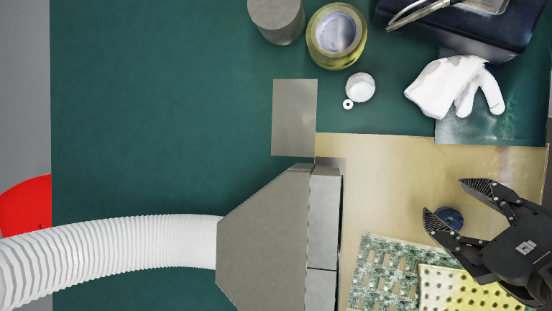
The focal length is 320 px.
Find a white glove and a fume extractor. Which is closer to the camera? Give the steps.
White glove: pixel (433, 84), depth: about 47.9 cm
Fume extractor: pixel (277, 271), depth: about 42.5 cm
Comparison: 42.5 < 47.9
Closer: fume extractor
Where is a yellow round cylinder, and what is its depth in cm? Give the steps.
Position in the image: (349, 54)
Edge pixels: (305, 36), (367, 36)
Size in the image = 367 - 305 = 62 px
Physical size: about 9.0 cm
Depth = focal length * physical size / size in the image = 320 * 9.0 / 62 = 46.5 cm
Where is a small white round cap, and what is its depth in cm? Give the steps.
Position in the image: (365, 88)
Edge pixels: (345, 87), (375, 87)
Size in the image = 375 - 345 = 30 px
Physical size: about 4.7 cm
Depth = focal length * physical size / size in the image = 320 * 4.7 / 30 = 50.1 cm
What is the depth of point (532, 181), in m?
0.480
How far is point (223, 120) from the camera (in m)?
0.562
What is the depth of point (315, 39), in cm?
47.2
